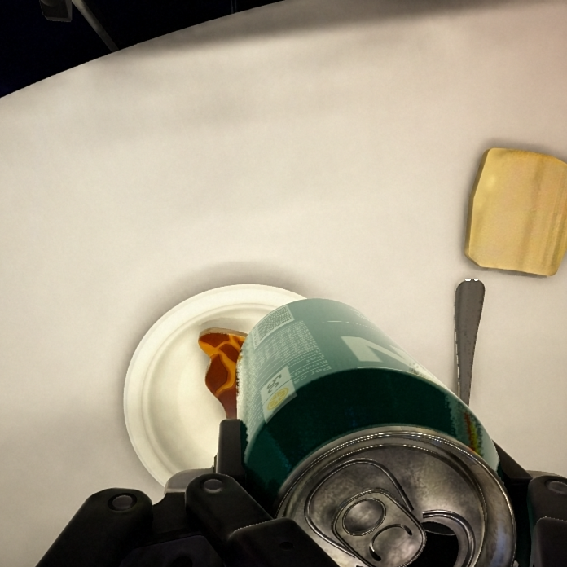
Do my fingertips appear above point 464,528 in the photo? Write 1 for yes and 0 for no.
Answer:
1.
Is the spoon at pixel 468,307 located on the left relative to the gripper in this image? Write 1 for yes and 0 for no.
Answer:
0
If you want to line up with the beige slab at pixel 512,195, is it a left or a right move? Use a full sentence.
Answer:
Compared with the jaws, the beige slab at pixel 512,195 is off to the right.
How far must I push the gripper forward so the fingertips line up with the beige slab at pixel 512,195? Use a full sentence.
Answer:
Depth-wise, along the approach, the beige slab at pixel 512,195 lies in front of the fingers by 16.4 centimetres.
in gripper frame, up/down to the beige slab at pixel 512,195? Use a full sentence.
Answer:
Relative to where the jaws point in the wrist view, the beige slab at pixel 512,195 is 7.8 centimetres up.
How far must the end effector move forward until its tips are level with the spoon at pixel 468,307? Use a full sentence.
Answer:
Along the gripper's pointing direction, the spoon at pixel 468,307 lies ahead of the fingertips by 16.9 centimetres.
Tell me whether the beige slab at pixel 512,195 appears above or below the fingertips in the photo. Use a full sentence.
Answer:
The beige slab at pixel 512,195 appears above the fingertips in the photo.
